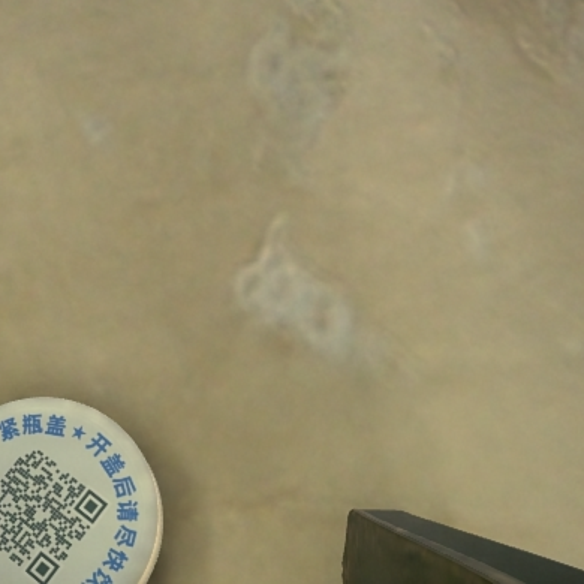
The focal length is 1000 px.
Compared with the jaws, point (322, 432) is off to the right.
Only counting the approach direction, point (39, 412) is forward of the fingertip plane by 1.1in.
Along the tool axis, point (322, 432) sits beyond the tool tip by 1.4in.
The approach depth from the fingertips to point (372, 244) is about 2.3in.
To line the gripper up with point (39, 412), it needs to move 0.3in to the left.
